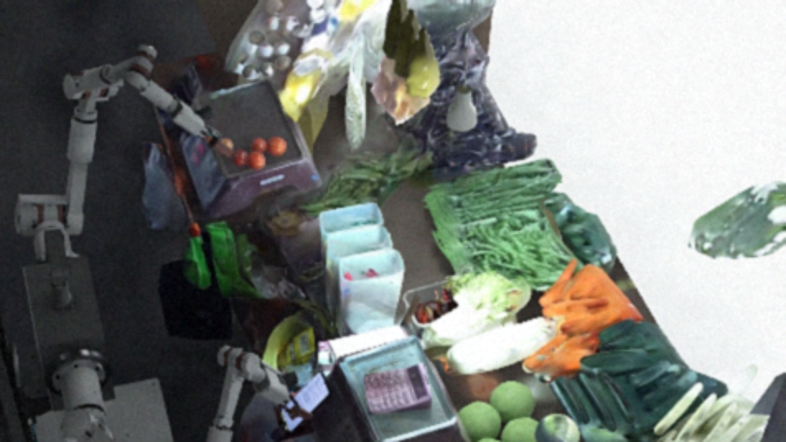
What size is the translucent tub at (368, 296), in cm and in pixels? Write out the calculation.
Physical size: about 15.6 cm
Edge pixels: (337, 293), (400, 293)
Size in the image = 400 - 337 = 63 px
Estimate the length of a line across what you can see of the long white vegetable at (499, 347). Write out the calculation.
Physical size: about 29.9 cm
Edge pixels: (446, 363), (556, 332)
Size in the image = sqrt((556 - 446)^2 + (363 - 332)^2) = 114 px
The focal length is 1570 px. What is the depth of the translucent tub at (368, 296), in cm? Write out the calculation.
Distance from the camera = focal length * physical size / size in the image = 1570 * 15.6 / 63 = 388.8 cm
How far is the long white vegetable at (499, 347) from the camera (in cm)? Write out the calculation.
Distance from the camera = focal length * physical size / size in the image = 1570 * 29.9 / 114 = 411.8 cm
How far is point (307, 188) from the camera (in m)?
4.257
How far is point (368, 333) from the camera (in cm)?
400.8
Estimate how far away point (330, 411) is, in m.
3.707
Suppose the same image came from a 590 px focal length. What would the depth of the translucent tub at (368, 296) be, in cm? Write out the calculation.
Distance from the camera = focal length * physical size / size in the image = 590 * 15.6 / 63 = 146.1 cm
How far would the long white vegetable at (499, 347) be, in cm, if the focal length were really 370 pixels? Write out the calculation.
Distance from the camera = focal length * physical size / size in the image = 370 * 29.9 / 114 = 97.0 cm
